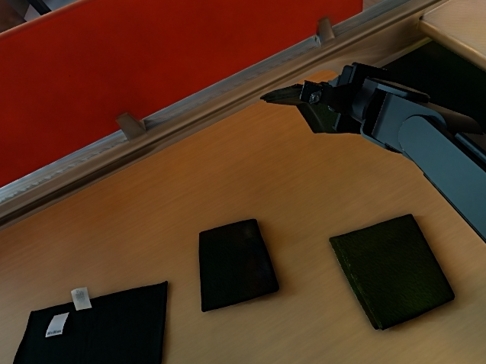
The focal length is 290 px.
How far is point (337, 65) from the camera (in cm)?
91.4
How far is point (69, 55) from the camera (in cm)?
60.2
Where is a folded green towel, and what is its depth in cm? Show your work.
Position in the image: (376, 253)
Edge pixels: (351, 288), (430, 249)
Size in the image = √((430 - 351)² + (288 - 249)²) = 88 px
Real size ≈ 15.8 cm
Depth = focal length · real size / size in the image = 290 · 15.8 / 88 = 52.1 cm
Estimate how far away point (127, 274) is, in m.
0.616
